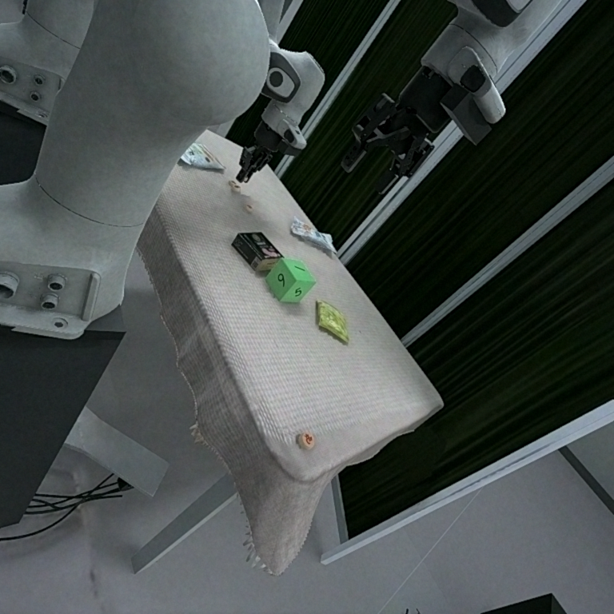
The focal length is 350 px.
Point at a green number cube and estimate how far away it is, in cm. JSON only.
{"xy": [285, 273], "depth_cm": 73.7}
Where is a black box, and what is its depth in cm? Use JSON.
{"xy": [261, 259], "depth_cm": 75.9}
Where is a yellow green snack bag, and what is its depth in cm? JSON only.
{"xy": [333, 316], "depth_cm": 81.5}
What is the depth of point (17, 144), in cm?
67.5
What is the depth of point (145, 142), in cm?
29.9
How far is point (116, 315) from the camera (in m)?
0.454
